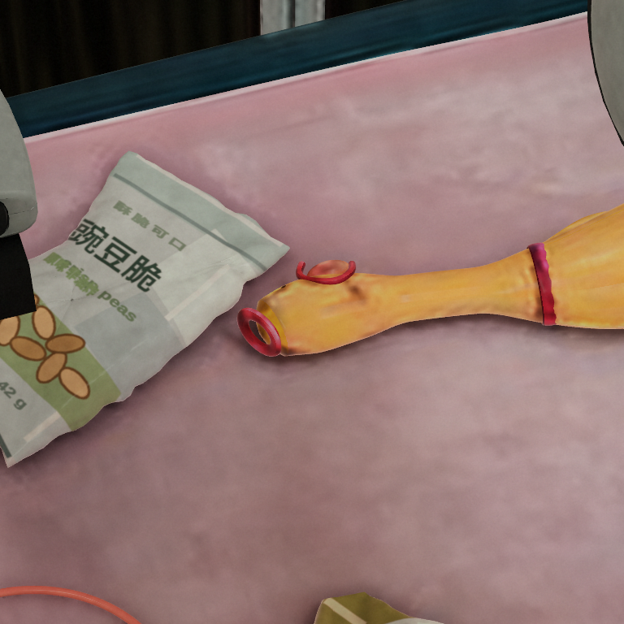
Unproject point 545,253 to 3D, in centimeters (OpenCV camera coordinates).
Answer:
(11.7, -3.0, 124.5)

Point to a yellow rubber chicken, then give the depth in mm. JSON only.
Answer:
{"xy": [570, 258], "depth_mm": 1236}

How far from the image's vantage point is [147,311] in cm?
123.4

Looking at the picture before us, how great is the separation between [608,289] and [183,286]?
8.35 inches

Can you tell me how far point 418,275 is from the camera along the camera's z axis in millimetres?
1249

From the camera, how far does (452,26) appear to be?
1.407m

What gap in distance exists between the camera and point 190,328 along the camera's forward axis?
4.067ft

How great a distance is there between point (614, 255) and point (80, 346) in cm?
26.6

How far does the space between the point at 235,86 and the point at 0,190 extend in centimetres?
51.6

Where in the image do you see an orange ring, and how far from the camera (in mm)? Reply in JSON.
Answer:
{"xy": [92, 601], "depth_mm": 1151}

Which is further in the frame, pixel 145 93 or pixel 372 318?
pixel 145 93

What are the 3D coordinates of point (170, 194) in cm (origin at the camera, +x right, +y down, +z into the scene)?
(-7.4, -6.2, 130.3)

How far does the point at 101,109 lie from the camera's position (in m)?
1.364

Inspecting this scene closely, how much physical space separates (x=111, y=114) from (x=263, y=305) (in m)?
0.186

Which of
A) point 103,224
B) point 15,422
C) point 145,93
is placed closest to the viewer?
point 15,422

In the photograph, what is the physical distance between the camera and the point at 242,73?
1382 millimetres

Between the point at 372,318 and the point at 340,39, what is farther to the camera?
the point at 340,39

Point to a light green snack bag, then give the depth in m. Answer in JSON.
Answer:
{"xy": [92, 305], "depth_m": 1.233}

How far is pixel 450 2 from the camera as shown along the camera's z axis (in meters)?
1.420

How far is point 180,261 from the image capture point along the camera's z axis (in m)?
1.263
